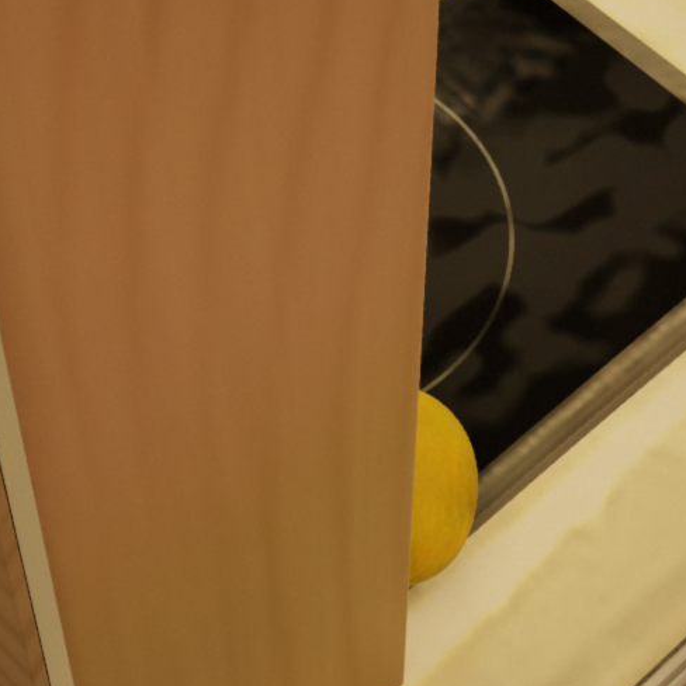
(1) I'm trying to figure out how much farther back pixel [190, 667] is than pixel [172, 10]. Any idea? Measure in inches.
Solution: 5.0
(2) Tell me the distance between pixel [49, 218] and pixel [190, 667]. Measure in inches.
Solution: 5.2
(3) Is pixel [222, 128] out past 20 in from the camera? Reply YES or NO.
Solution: NO
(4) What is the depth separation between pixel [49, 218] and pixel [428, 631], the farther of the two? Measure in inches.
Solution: 8.0
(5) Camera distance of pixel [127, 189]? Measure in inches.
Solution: 12.7
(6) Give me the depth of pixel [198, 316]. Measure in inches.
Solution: 13.9
